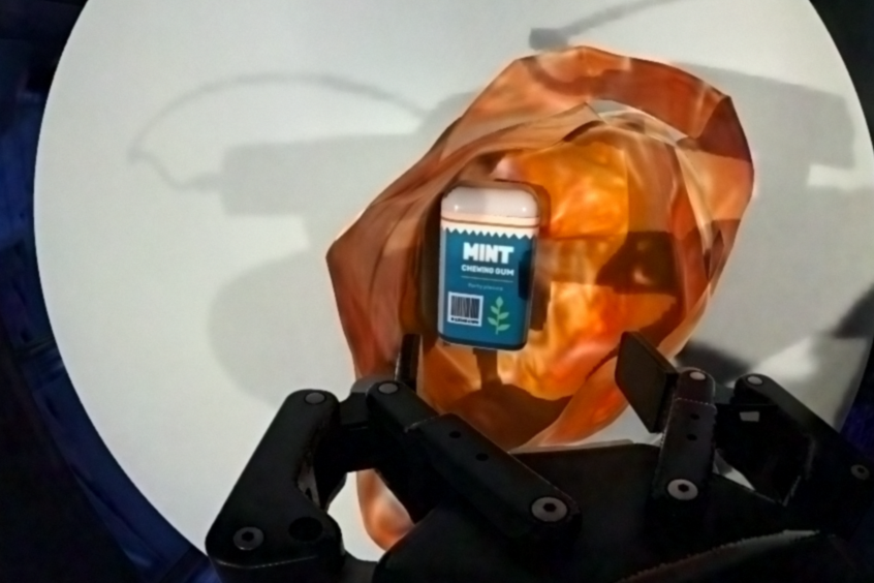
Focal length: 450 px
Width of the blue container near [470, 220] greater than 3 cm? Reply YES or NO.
YES
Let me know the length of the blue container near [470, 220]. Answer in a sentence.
Measured end to end, the blue container near [470, 220] is approximately 9.8 cm.
